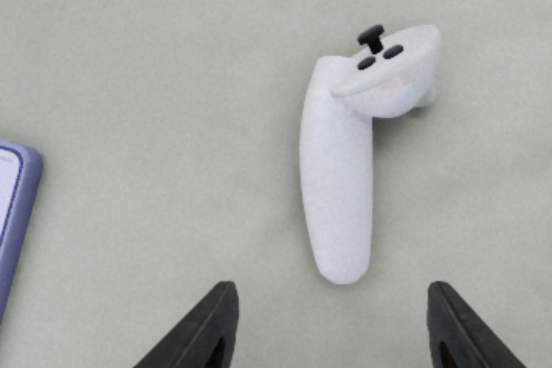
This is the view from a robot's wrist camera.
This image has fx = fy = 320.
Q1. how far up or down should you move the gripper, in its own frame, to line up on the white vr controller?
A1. 2.2 cm up

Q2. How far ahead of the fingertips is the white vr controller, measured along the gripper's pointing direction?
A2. around 6.0 cm

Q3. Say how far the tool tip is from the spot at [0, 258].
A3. around 18.6 cm

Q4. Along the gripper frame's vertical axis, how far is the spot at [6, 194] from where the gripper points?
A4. 1.5 cm down

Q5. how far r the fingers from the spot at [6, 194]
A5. around 18.6 cm

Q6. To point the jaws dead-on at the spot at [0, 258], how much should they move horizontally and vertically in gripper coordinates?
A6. 17.5 cm left / 4.3 cm down

